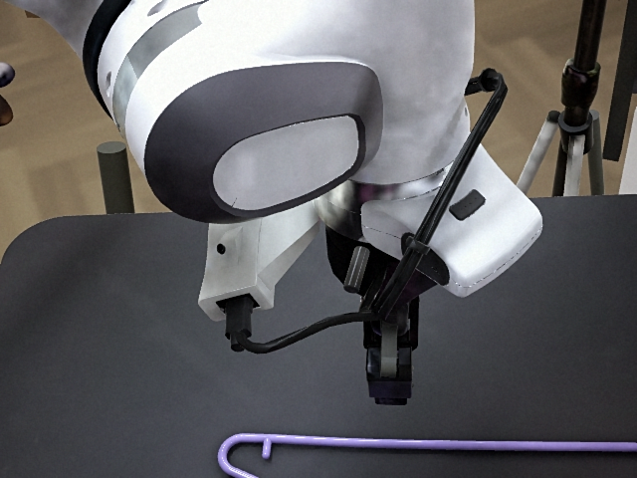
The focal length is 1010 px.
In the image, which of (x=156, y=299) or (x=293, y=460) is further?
(x=156, y=299)

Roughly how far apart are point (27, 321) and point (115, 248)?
0.11 metres

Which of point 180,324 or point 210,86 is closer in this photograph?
point 210,86

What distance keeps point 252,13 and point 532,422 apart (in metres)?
0.49

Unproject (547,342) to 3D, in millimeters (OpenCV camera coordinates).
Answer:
(196, 88, 863)

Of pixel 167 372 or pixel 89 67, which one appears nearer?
pixel 89 67

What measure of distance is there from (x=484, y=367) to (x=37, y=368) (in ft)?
1.26

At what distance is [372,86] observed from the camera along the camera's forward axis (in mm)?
454

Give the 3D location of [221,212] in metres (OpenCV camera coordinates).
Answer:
(-0.044, -0.012, 0.458)

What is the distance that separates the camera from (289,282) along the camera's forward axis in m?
0.93

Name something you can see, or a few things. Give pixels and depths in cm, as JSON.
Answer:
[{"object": "light purple coat hanger", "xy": [447, 443], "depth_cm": 79.3}]

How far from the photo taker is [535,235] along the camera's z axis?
0.53m

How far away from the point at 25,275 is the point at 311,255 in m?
0.27

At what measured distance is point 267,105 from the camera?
43.1 cm

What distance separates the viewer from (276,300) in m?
0.92

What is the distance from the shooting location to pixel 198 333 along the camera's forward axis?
896 millimetres

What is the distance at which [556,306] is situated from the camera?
89.0 centimetres

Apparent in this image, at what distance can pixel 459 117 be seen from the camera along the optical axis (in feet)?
1.69
